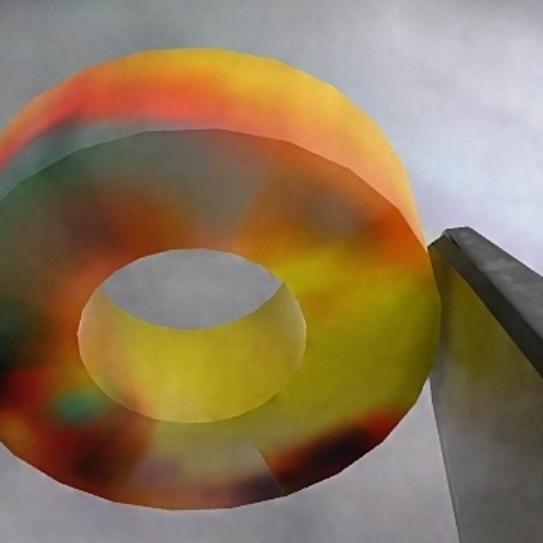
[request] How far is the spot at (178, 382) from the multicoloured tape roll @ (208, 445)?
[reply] 0.3 in
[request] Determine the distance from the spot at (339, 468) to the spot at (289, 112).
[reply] 1.7 in
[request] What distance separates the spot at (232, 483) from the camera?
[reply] 6.0 in
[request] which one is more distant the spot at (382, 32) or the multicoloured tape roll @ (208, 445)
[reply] The spot at (382, 32)
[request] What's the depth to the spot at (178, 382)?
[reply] 5.9 in
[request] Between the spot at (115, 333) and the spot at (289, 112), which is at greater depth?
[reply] The spot at (115, 333)
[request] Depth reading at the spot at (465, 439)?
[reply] 5.2 in
